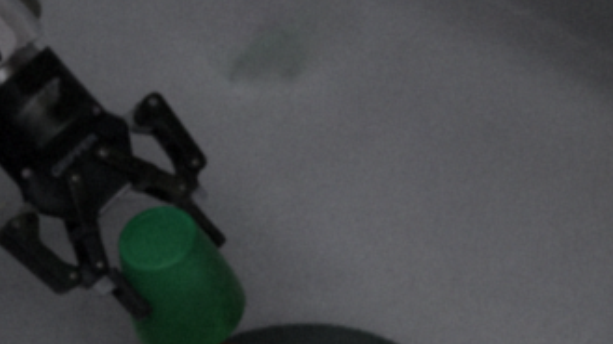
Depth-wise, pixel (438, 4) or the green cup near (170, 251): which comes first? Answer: the green cup near (170, 251)
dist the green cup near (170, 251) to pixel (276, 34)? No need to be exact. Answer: 0.5 meters
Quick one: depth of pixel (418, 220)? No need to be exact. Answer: 1.9 meters
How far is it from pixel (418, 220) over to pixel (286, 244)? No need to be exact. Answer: 0.1 meters
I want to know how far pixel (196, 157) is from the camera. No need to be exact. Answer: 1.7 meters
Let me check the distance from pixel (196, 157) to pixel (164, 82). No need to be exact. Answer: 0.4 meters
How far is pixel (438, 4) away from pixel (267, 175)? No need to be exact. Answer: 0.2 meters
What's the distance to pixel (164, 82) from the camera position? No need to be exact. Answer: 2.1 meters
